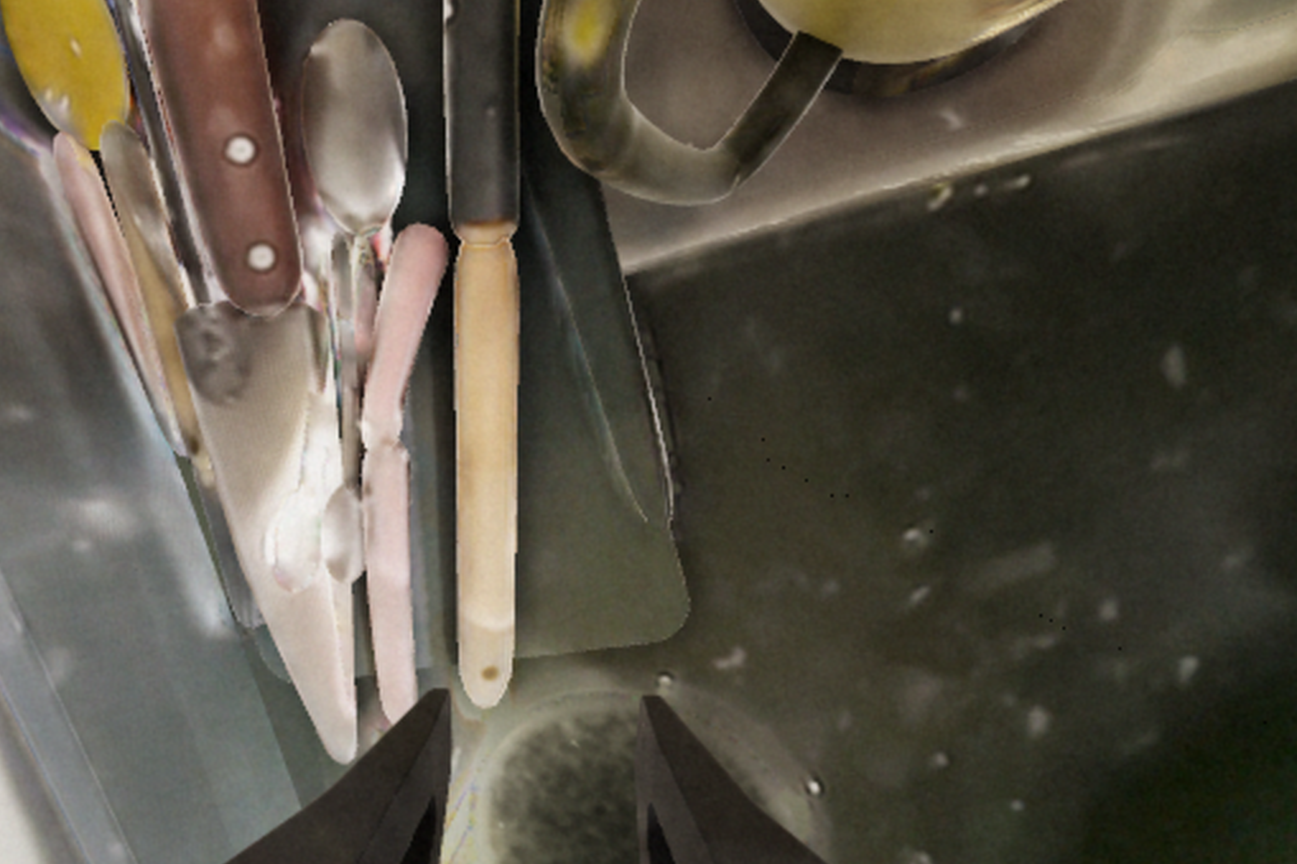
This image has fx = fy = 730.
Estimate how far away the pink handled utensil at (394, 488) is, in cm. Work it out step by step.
Actual size ≈ 15.7 cm
Opposite edges: (379, 697), (413, 224)
Size in pixels = √((413 − 379)² + (697 − 224)²) = 474 px
Depth = focal length × actual size / size in pixels = 730 × 15.7 / 474 = 24.2 cm
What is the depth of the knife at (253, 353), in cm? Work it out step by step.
Actual size ≈ 4.6 cm
Opposite edges: (183, 369), (330, 337)
Size in pixels = √((330 − 183)² + (369 − 337)²) = 150 px
Depth = focal length × actual size / size in pixels = 730 × 4.6 / 150 = 22.4 cm
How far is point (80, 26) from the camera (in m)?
0.222
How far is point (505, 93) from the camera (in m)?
0.183
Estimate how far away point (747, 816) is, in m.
0.072
